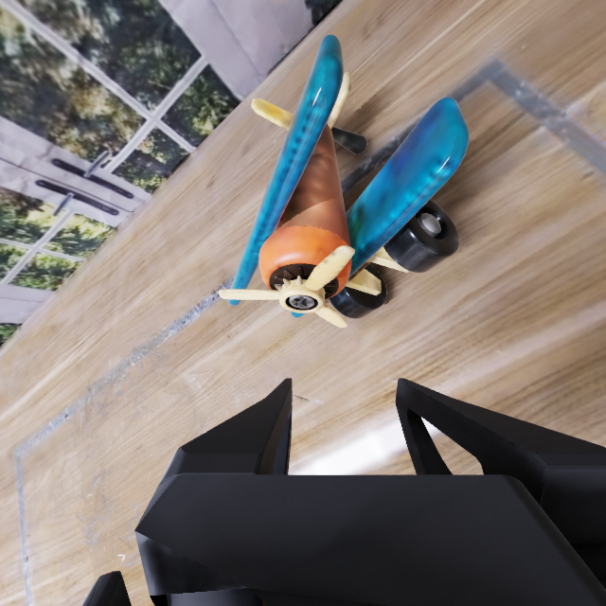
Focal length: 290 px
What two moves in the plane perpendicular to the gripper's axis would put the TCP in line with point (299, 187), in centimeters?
2.2 cm to the left and 9.6 cm up

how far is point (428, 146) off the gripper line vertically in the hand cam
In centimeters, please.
11.5 cm up

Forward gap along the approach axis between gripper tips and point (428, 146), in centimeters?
7.7 cm

